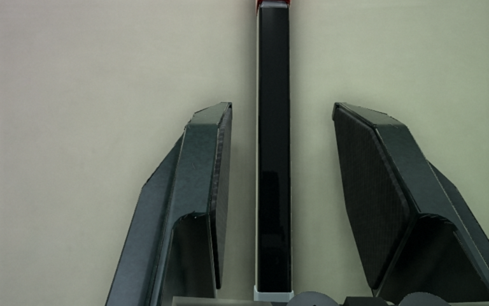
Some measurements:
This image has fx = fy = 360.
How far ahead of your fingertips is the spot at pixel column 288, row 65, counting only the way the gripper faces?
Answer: 0.3 inches.
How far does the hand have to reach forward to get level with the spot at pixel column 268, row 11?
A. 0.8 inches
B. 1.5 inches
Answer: A
